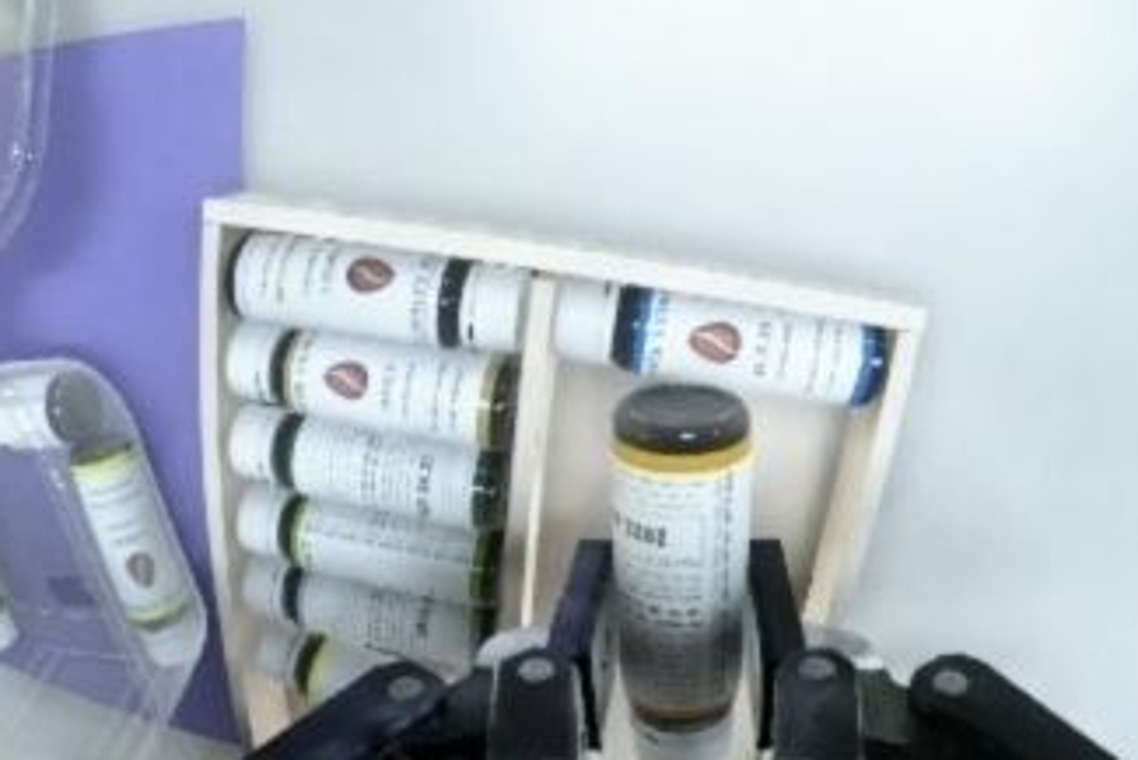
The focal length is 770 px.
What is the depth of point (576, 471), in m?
0.208
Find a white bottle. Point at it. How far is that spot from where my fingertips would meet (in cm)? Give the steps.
Where the fingertips would meet: at (681, 581), depth ≈ 14.7 cm
White bottle: at (695, 597), depth ≈ 12.2 cm
Forward = object depth − fingertip depth = 12.2 − 14.7 = -2.5 cm
Right of the fingertips ≈ 0.2 cm
Down from the fingertips ≈ -0.6 cm
Total distance = √(forward² + right² + down²) = √((-2.5)² + 0.2² + (-0.6)²) = 2.6 cm
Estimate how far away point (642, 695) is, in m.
0.130
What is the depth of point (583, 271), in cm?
17.0
